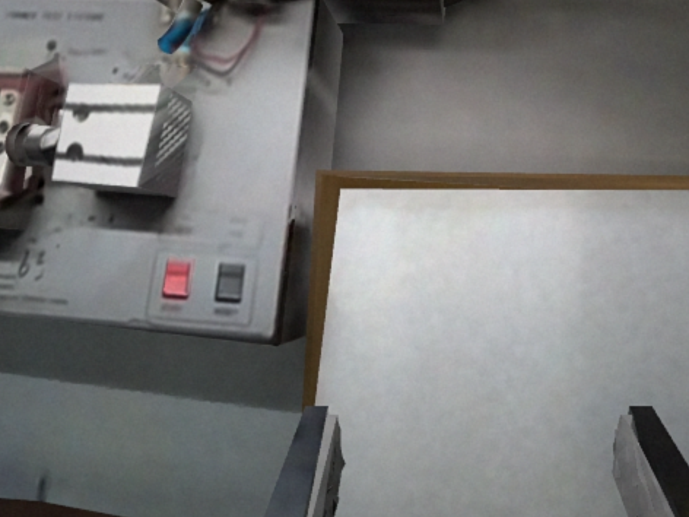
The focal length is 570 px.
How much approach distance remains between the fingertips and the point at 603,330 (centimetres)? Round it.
Around 14 centimetres
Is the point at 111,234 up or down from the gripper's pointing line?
Down
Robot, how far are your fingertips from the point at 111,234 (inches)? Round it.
Around 10 inches
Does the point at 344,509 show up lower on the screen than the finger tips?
Yes
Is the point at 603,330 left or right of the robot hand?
Right
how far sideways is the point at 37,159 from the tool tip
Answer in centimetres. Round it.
20 centimetres left
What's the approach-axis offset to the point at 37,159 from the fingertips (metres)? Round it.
Around 0.18 metres
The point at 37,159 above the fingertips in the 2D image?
Yes
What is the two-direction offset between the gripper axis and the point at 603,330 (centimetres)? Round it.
7 centimetres right, 7 centimetres down
